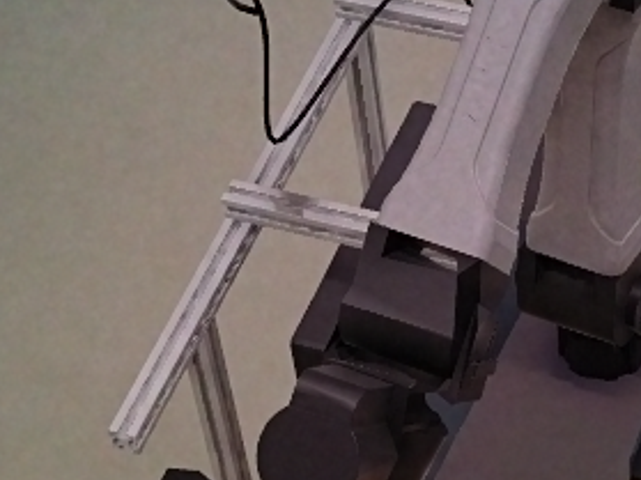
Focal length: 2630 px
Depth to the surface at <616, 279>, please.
1.57 m.
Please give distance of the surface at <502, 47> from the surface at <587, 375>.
0.37 m.
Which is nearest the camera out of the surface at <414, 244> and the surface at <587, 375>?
The surface at <414, 244>.
